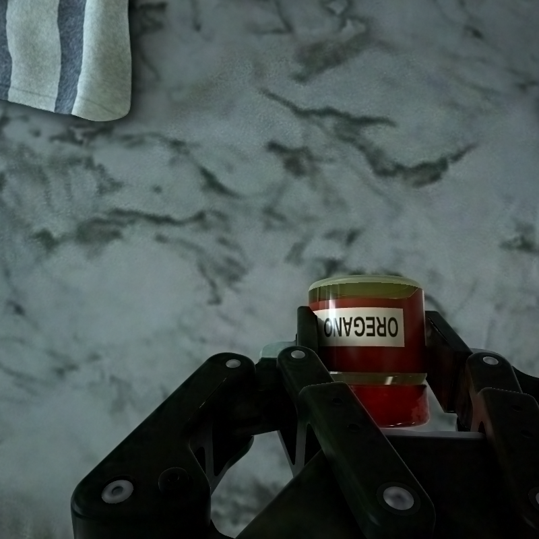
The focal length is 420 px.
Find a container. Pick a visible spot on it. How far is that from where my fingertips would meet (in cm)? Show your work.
Where the fingertips would meet: at (362, 329), depth ≈ 17.1 cm
Container: at (365, 326), depth ≈ 14.4 cm
Forward = object depth - fingertip depth = 14.4 - 17.1 = -2.7 cm
Right of the fingertips ≈ -0.4 cm
Down from the fingertips ≈ -0.5 cm
Total distance = sqrt(forward^2 + right^2 + down^2) = sqrt((-2.7)^2 + (-0.4)^2 + (-0.5)^2) = 2.8 cm
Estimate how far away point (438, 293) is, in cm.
22.8
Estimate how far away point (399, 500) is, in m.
0.07
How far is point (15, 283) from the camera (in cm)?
22.9
